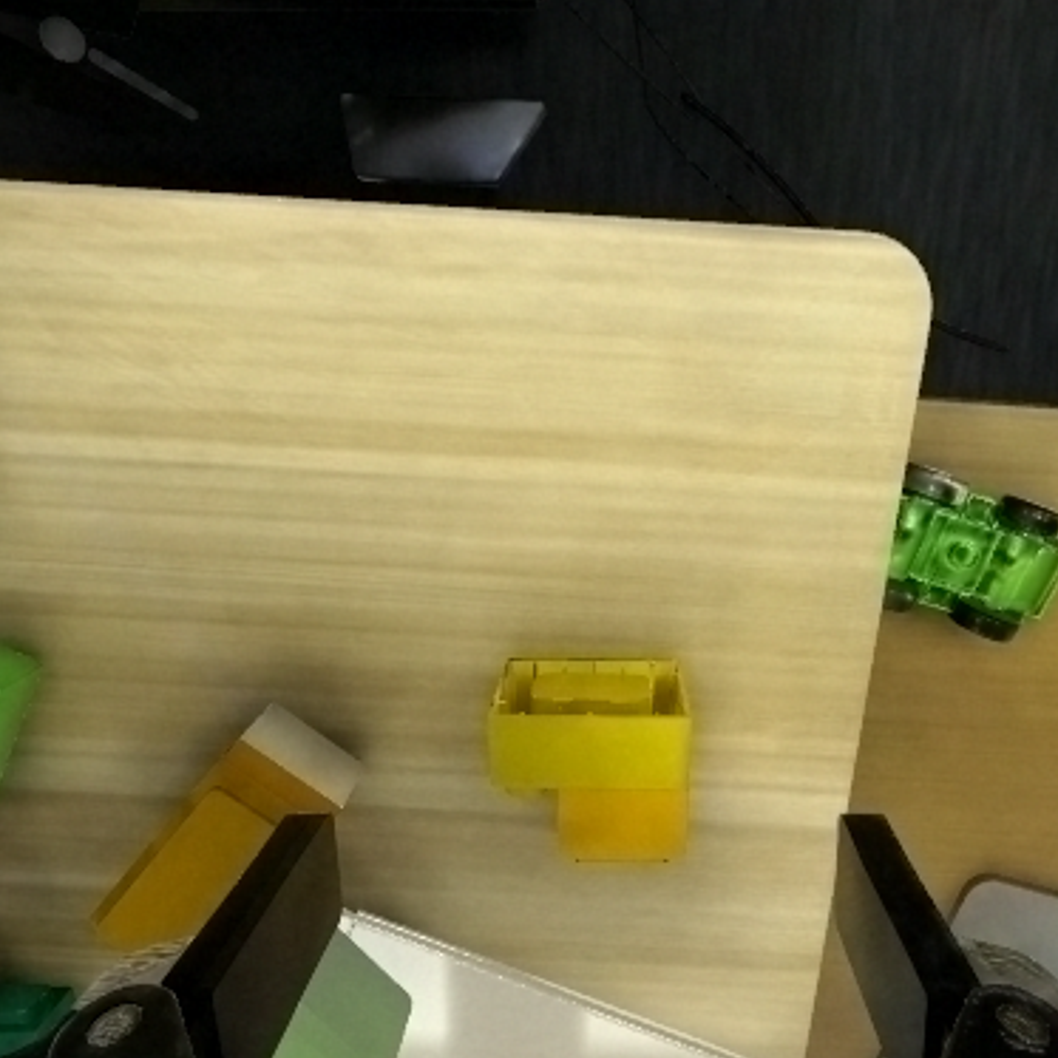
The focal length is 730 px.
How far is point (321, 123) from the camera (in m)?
0.93
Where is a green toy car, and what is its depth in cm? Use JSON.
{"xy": [991, 597], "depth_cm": 31.5}
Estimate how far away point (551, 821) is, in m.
0.22
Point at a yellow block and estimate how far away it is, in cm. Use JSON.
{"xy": [625, 704], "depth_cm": 17.8}
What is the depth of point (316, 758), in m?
0.20
